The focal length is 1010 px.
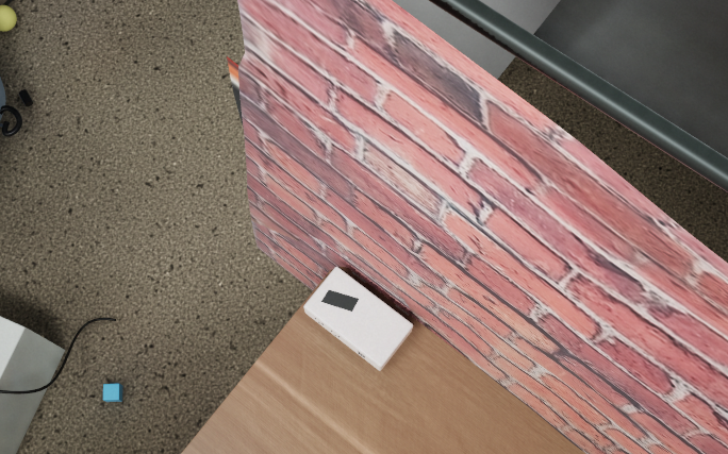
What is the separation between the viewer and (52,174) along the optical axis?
2.48 metres

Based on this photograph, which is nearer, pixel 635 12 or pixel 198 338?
pixel 635 12

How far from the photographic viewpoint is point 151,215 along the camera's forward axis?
2.45m

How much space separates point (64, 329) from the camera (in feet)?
7.78

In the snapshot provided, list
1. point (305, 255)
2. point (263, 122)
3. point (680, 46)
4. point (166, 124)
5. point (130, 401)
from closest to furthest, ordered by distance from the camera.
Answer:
point (263, 122) < point (305, 255) < point (680, 46) < point (130, 401) < point (166, 124)

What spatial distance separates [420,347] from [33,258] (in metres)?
1.31

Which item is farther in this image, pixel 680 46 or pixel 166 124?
pixel 166 124

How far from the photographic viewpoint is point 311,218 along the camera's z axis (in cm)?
139.1

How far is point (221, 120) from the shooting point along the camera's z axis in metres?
2.52

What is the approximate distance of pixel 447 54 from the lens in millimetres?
714

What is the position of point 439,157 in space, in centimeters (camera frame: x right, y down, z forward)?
(6.9, -6.3, 92.2)

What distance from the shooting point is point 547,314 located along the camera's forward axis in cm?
104.3

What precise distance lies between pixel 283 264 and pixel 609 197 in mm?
1099

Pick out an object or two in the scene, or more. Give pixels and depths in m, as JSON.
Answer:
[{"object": "white power outlet box", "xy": [382, 330], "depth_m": 1.403}]

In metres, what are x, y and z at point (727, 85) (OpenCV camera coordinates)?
(0.769, -0.299, 2.136)

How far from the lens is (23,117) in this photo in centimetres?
251.8

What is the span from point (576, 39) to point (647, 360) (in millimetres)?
1550

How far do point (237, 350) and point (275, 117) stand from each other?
130.2cm
